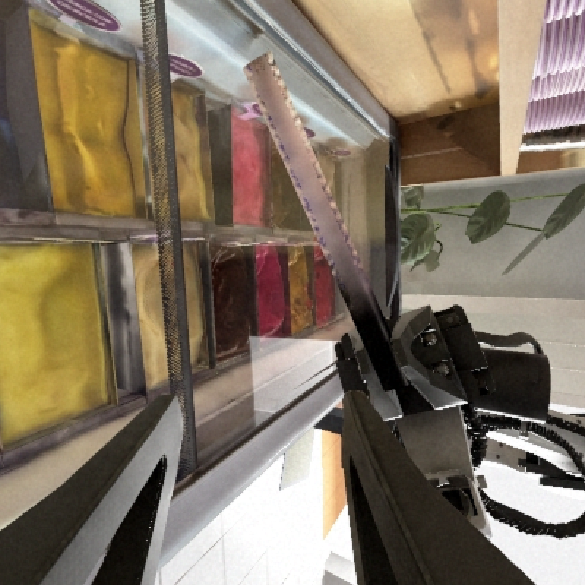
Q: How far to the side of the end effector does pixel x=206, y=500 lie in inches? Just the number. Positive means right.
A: -2.9
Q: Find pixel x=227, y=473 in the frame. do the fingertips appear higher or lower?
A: Higher
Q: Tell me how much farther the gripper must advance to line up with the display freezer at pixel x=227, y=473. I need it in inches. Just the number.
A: 6.0
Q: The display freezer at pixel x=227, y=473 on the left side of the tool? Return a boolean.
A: True
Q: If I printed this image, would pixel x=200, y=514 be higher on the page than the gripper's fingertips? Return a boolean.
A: False
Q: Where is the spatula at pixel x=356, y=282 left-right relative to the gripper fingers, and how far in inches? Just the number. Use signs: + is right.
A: 1.8
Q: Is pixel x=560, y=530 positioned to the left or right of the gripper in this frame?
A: right
